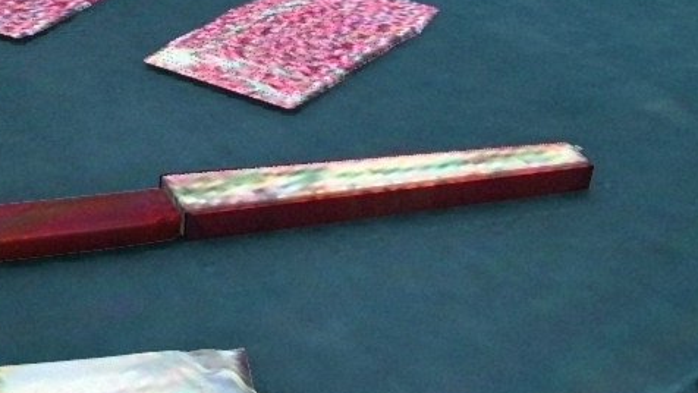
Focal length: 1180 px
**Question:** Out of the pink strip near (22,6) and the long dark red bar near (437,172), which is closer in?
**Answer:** long dark red bar

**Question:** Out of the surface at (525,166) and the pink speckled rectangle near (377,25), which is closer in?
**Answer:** surface at (525,166)

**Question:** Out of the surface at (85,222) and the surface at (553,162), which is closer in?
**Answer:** surface at (85,222)

